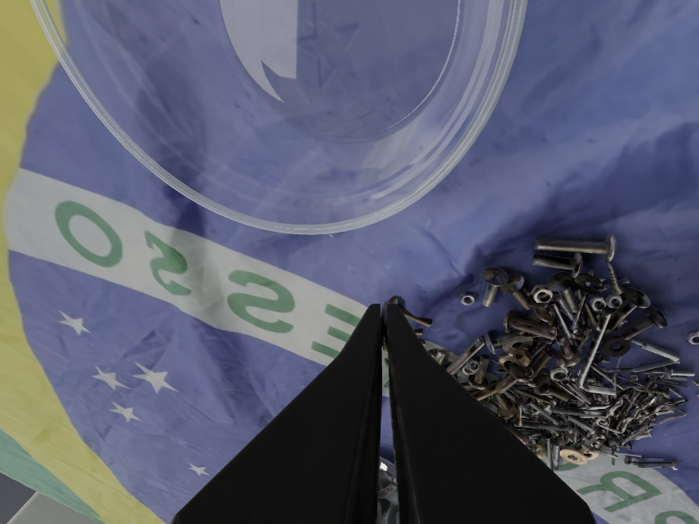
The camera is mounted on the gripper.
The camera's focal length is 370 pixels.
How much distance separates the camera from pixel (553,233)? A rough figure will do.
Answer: It's roughly 6 in from the lens.
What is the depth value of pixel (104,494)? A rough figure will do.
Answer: Depth: 19 in.
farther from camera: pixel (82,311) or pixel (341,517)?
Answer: Pixel (82,311) sits farther back.
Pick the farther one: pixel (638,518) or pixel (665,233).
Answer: Pixel (638,518), it's more distant.
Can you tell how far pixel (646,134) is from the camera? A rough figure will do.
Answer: Looks like 5 in.
